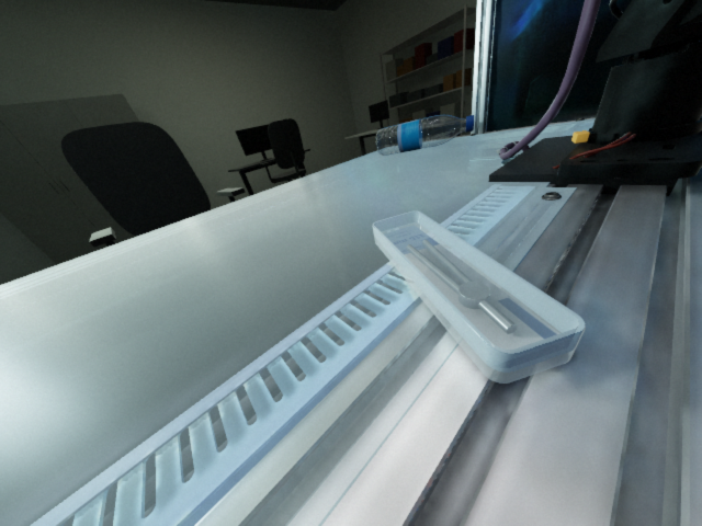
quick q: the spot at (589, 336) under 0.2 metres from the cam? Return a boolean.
true
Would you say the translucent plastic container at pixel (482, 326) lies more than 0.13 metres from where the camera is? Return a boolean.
false
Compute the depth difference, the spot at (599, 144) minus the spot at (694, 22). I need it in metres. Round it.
approximately 0.06 metres
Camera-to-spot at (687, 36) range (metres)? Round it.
approximately 0.16 metres
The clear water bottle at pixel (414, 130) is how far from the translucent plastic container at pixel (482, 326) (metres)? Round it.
approximately 0.54 metres
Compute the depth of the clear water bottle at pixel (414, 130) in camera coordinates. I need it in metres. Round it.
approximately 0.50 metres
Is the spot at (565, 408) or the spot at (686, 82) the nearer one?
the spot at (565, 408)
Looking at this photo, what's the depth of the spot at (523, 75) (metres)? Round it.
approximately 0.46 metres
